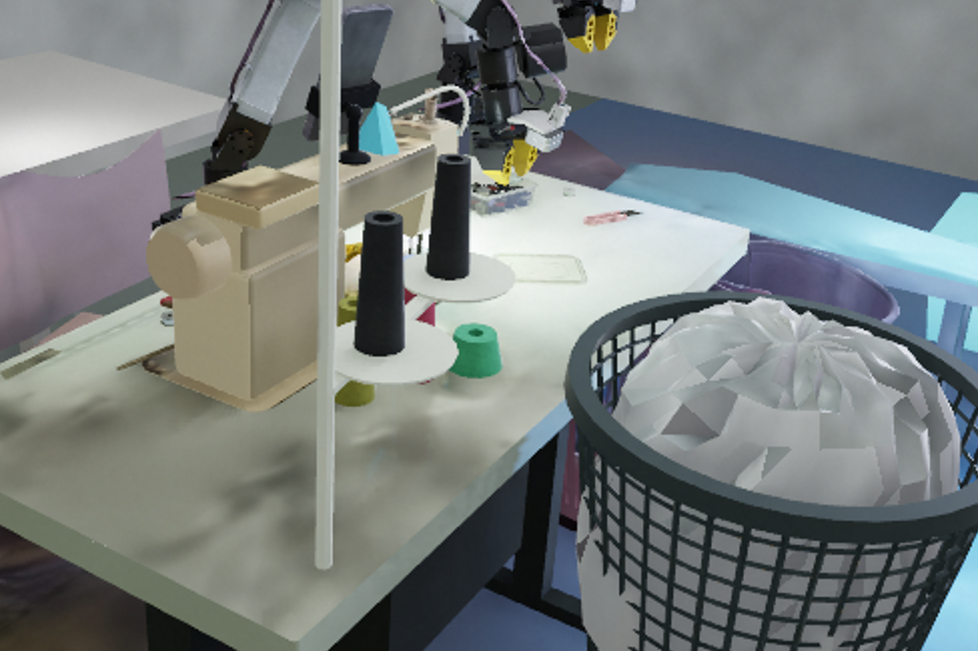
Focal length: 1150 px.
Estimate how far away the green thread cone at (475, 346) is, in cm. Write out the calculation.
True size ≈ 6.7 cm
Edges: (475, 322), (475, 378)
Apparent size = 378 - 322 = 56 px
Depth = focal length * true size / apparent size = 1150 * 6.7 / 56 = 137.6 cm
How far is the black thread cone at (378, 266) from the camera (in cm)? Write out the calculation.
True size ≈ 12.1 cm
Edges: (378, 210), (378, 356)
Apparent size = 356 - 210 = 146 px
Depth = focal length * true size / apparent size = 1150 * 12.1 / 146 = 95.3 cm
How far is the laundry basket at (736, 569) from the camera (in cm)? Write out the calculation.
True size ≈ 35.1 cm
Edges: (581, 602), (957, 574)
Apparent size = sqrt((957 - 581)^2 + (602 - 574)^2) = 377 px
Depth = focal length * true size / apparent size = 1150 * 35.1 / 377 = 107.1 cm
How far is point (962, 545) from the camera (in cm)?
101.4
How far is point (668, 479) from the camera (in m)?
0.963
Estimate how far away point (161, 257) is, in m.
1.122
